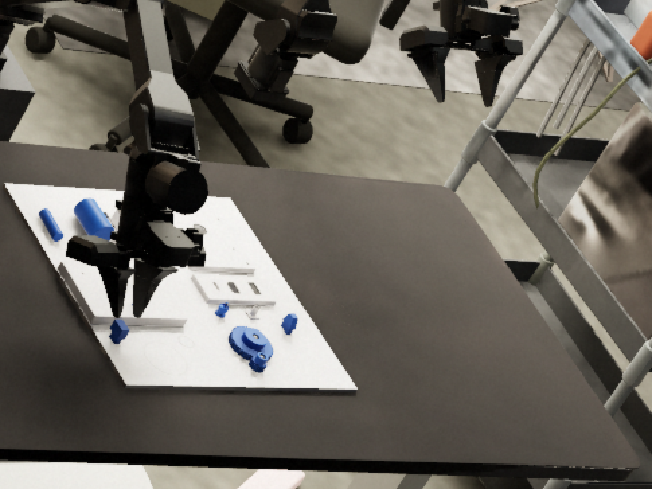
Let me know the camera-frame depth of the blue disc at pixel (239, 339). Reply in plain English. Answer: Along the camera's viewing axis, the blue disc at pixel (239, 339) is 14.0 ft out.
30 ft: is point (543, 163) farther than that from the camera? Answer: no
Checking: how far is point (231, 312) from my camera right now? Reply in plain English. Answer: Point (231, 312) appears at a camera distance of 14.2 ft.
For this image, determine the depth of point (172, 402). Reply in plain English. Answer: Judging by eye, point (172, 402) is 13.5 ft from the camera.
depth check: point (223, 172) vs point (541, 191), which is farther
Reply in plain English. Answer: Comparing point (541, 191) and point (223, 172), the more distant object is point (541, 191).
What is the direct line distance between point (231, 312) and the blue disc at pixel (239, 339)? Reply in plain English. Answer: distance from point (231, 312) to the blue disc at pixel (239, 339) is roughly 0.2 ft
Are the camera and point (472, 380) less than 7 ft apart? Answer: no
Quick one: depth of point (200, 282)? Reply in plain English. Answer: Relative to the camera, point (200, 282) sits at a depth of 14.2 ft.
